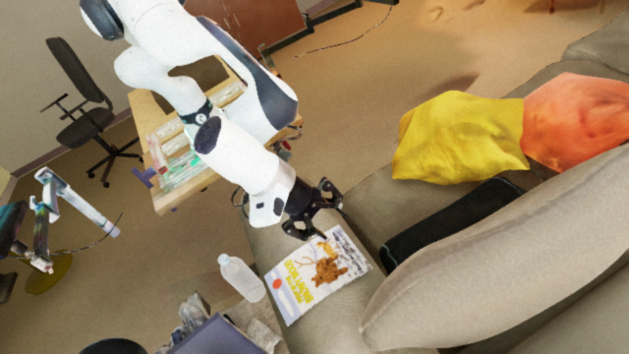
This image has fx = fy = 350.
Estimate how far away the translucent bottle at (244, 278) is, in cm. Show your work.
Actual size ≈ 6.3 cm
Endpoints: (235, 288), (252, 271)
Apparent size = √((252 - 235)² + (288 - 271)²) = 24 px
Distance from the camera = focal length · actual size / apparent size = 350 · 6.3 / 24 = 91.9 cm
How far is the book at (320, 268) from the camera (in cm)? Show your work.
Actual size ≈ 22.5 cm
Endpoints: (275, 299), (354, 245)
Apparent size = √((354 - 275)² + (299 - 245)²) = 96 px
Distance from the camera = focal length · actual size / apparent size = 350 · 22.5 / 96 = 82.0 cm
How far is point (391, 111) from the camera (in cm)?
243.5
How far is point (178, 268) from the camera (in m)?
2.11
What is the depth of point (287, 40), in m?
1.41
